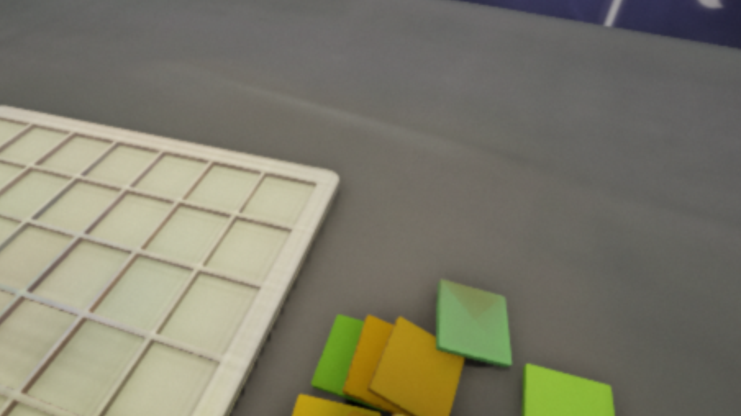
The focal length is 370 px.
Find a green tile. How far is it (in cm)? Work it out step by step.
Pixel: (479, 325)
Endpoints: (436, 313), (508, 332)
Size in pixels = √((508 − 436)² + (332 − 313)²) = 74 px
Actual size ≈ 2.7 cm
Distance = focal length × actual size ÷ size in pixels = 370 × 2.7 ÷ 74 = 13.5 cm
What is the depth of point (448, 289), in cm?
13.6
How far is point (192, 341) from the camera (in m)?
0.132
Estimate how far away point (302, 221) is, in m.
0.163
